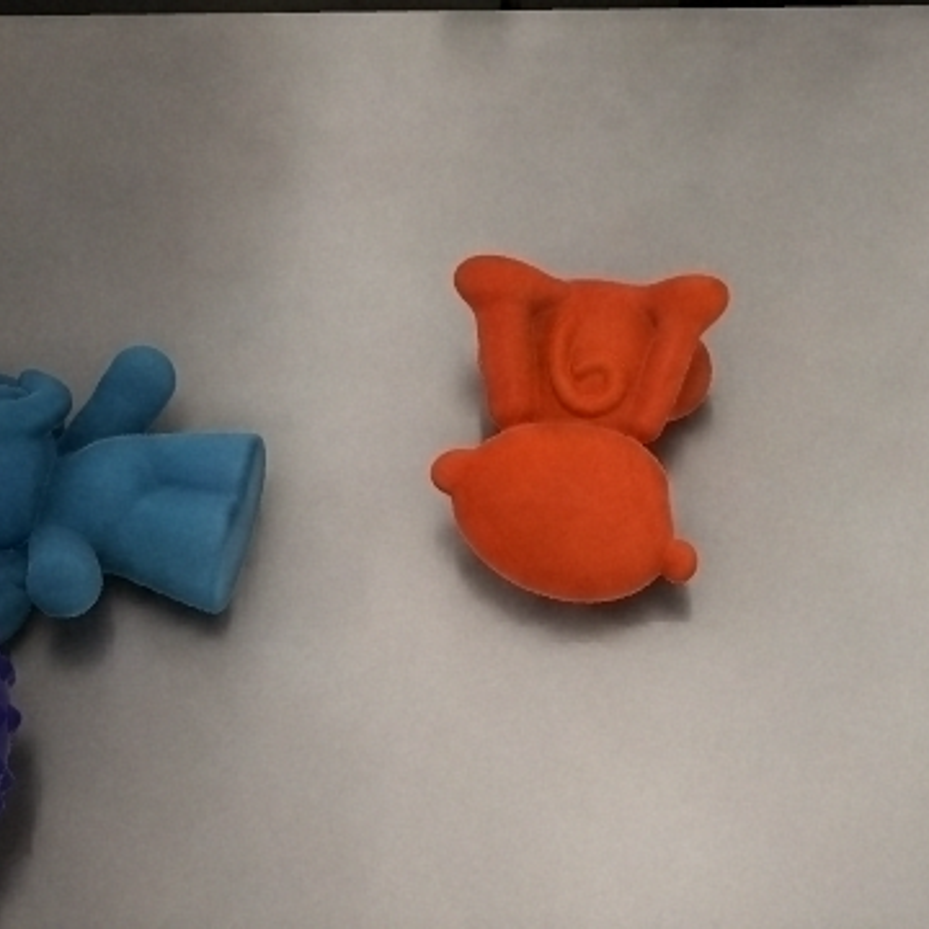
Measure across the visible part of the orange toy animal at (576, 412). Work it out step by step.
True size ≈ 7.9 cm
Edges: (554, 598), (593, 279)
Size in the image = sqrt((593 - 554)^2 + (598 - 279)^2) = 321 px
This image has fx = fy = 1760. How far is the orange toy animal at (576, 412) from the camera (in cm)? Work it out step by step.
Distance = focal length * true size / size in the image = 1760 * 7.9 / 321 = 43.3 cm
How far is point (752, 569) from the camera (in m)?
0.430
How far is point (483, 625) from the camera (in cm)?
41.8
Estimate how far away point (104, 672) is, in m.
0.406
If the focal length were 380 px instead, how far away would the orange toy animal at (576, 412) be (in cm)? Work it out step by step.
Distance = focal length * true size / size in the image = 380 * 7.9 / 321 = 9.4 cm
